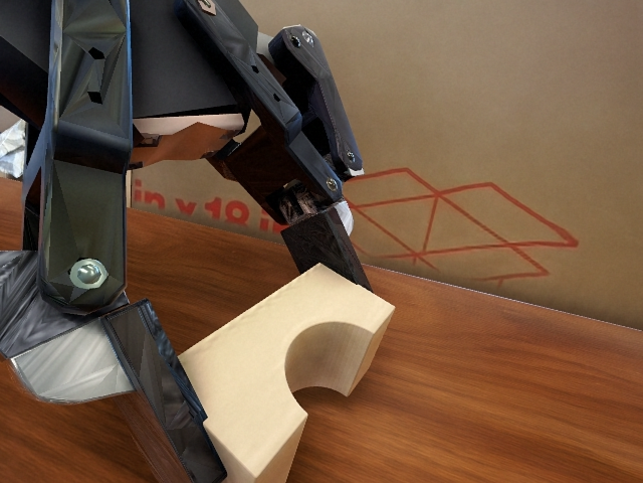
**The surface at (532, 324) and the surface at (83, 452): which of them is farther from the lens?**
The surface at (532, 324)

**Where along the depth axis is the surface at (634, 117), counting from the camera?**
169 mm

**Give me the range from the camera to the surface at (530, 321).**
171 mm

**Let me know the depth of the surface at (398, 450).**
107 mm

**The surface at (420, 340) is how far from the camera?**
153 mm

